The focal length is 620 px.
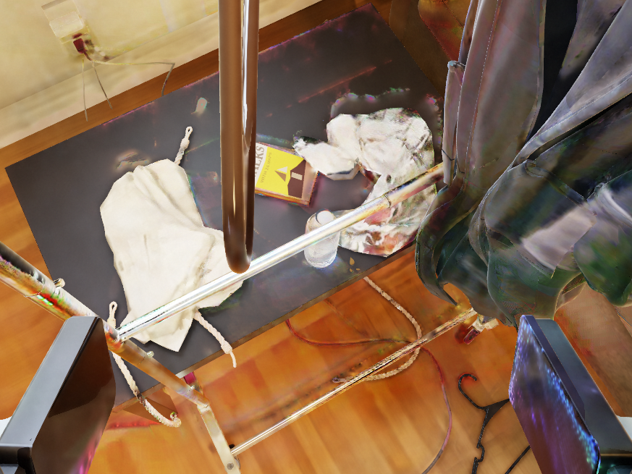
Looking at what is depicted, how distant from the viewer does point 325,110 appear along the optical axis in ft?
4.388

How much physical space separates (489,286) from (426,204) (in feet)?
1.253

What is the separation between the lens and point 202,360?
114.6 cm

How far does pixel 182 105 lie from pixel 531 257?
34.21 inches

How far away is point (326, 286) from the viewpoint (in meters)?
1.199

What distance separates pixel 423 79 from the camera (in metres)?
1.371

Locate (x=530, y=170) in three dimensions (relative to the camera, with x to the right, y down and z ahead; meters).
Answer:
(0.214, -0.066, 0.620)

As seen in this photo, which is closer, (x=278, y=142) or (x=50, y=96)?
(x=278, y=142)

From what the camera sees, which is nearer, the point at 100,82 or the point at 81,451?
the point at 81,451

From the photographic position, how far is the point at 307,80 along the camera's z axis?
4.471 ft

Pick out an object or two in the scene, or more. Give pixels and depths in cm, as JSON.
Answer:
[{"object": "metal clothes rack", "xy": [262, 262], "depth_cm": 77.2}, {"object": "white twisted rope", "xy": [177, 420], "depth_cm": 125.9}, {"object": "yellow book", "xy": [295, 182], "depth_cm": 125.3}, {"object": "dark brown clothes hanger", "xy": [237, 129], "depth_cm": 16.7}, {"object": "crumpled white floral cloth", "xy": [356, 142], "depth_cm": 124.7}]

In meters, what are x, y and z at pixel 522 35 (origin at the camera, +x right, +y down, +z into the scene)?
(0.195, -0.191, 0.584)

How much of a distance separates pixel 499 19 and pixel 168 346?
0.813 meters

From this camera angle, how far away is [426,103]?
1349 millimetres

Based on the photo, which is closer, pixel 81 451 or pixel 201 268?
pixel 81 451

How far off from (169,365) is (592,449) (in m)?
1.110

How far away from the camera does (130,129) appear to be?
1311 millimetres

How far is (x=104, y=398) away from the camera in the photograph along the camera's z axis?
0.127 m
